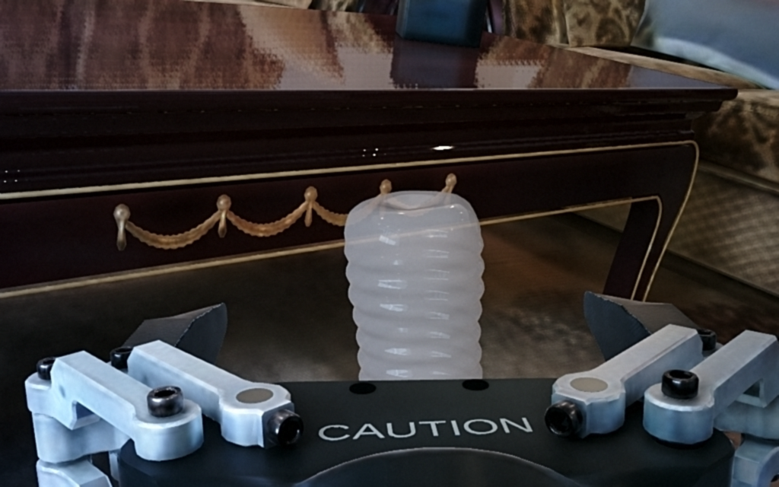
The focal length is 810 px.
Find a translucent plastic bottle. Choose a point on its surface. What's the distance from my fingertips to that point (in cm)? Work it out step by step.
Where the fingertips would meet: at (404, 297), depth ≈ 23.8 cm
Translucent plastic bottle: at (421, 335), depth ≈ 31.0 cm
Forward = object depth − fingertip depth = 31.0 − 23.8 = 7.2 cm
Right of the fingertips ≈ 0.8 cm
Down from the fingertips ≈ 1.9 cm
Total distance = √(forward² + right² + down²) = √(7.2² + 0.8² + 1.9²) = 7.5 cm
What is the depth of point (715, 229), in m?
1.874
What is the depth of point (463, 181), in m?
1.090
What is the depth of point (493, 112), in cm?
105.0
